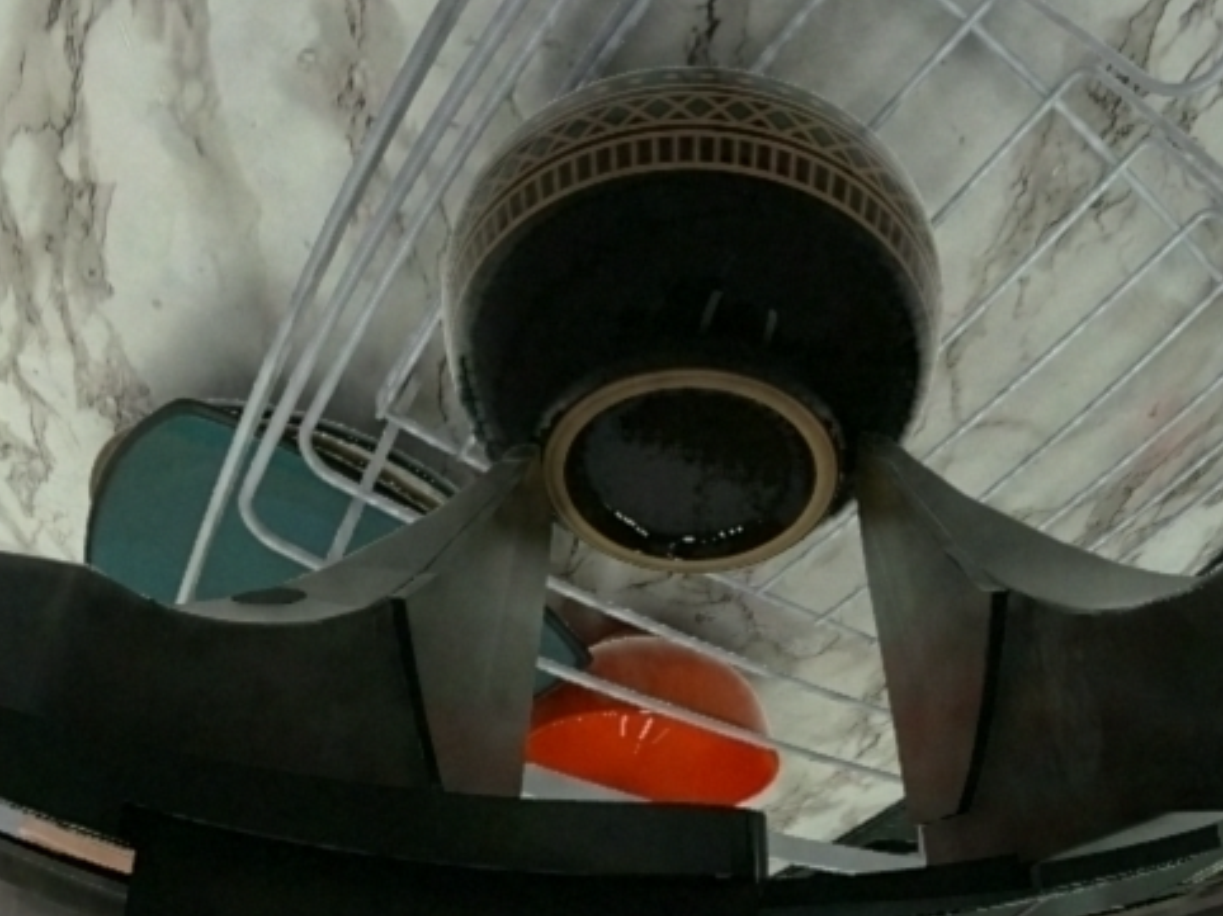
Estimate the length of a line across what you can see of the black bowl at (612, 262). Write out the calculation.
True size ≈ 9.8 cm
Edge pixels: (692, 66), (692, 573)
Apparent size = 573 - 66 = 507 px
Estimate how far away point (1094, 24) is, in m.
0.196
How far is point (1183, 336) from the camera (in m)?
0.256
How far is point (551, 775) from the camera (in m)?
0.214
